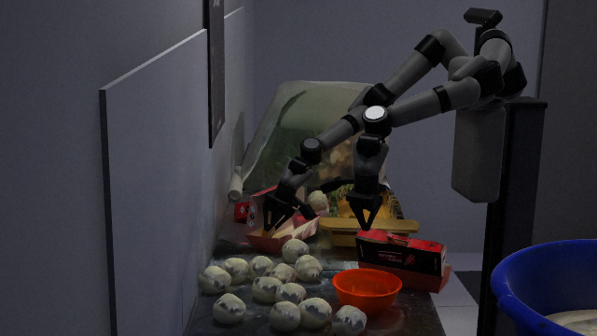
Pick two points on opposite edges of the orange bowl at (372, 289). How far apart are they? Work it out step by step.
True size ~ 15.5 cm
Edges: (335, 274), (393, 302)
Size in pixels = sqrt((393 - 335)**2 + (302 - 274)**2) = 64 px
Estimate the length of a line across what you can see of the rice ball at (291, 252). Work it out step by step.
True size ~ 6.7 cm
Edges: (285, 259), (303, 241)
Size in pixels = sqrt((303 - 285)**2 + (259 - 241)**2) = 25 px
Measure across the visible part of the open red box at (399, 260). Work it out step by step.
True size ~ 25.3 cm
Edges: (357, 251), (450, 271)
Size in pixels = sqrt((450 - 357)**2 + (271 - 251)**2) = 95 px
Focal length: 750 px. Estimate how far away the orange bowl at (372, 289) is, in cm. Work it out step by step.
Depth = focal length * true size / size in pixels = 750 * 15.5 / 64 = 181.6 cm
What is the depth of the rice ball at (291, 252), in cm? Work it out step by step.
Depth = focal length * true size / size in pixels = 750 * 6.7 / 25 = 201.0 cm
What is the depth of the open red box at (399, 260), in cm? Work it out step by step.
Depth = focal length * true size / size in pixels = 750 * 25.3 / 95 = 199.7 cm
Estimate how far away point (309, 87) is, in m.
2.724
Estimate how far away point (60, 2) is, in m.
0.774
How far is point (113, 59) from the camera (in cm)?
99.9
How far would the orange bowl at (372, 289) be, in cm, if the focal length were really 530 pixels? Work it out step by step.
Depth = focal length * true size / size in pixels = 530 * 15.5 / 64 = 128.4 cm
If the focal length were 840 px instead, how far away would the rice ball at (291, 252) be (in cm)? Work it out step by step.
Depth = focal length * true size / size in pixels = 840 * 6.7 / 25 = 225.1 cm
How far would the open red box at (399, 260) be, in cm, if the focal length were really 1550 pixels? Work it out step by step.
Depth = focal length * true size / size in pixels = 1550 * 25.3 / 95 = 412.8 cm
